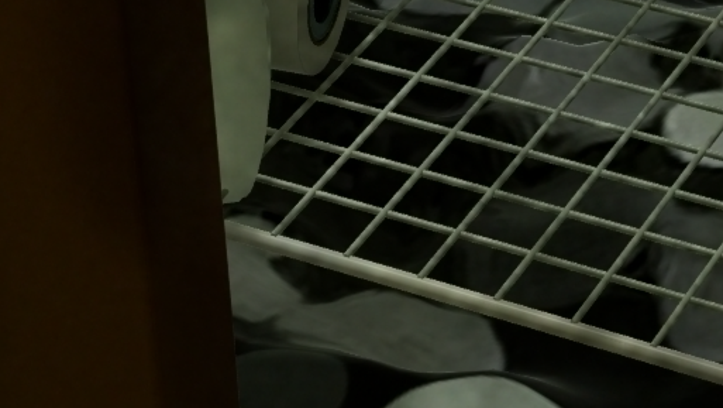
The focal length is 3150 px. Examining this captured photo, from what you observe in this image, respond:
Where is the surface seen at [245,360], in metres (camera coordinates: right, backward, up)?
(-0.045, -1.219, -0.060)

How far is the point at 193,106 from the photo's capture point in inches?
31.80

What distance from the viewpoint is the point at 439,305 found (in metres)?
1.285

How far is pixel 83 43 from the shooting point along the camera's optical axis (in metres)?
0.769

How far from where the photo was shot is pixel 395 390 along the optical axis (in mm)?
1200

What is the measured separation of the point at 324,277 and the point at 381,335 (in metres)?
0.046

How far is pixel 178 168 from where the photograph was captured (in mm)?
810

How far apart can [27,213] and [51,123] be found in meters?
0.036

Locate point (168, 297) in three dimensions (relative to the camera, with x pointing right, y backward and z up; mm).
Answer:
(-51, -826, -24)

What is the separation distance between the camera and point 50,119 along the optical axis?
792mm

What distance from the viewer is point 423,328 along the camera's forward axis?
1269 millimetres

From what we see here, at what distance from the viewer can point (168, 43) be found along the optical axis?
784 mm

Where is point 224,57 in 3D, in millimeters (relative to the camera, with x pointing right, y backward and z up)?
(-45, -1051, 49)

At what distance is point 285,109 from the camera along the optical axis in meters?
1.357
